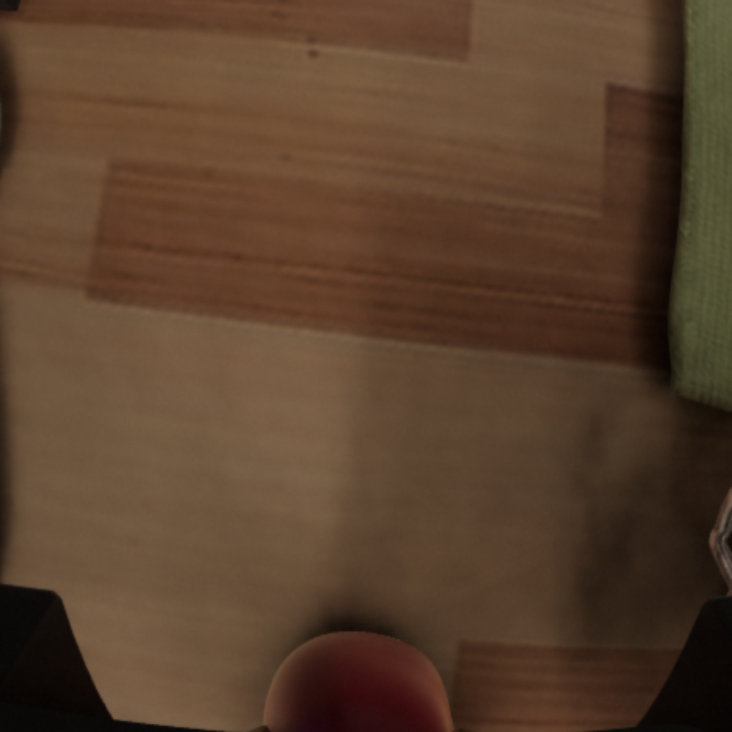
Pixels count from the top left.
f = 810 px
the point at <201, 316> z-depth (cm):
16
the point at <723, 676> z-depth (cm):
5
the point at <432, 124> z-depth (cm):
16
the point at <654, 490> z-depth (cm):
16
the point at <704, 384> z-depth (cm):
15
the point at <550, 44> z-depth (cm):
16
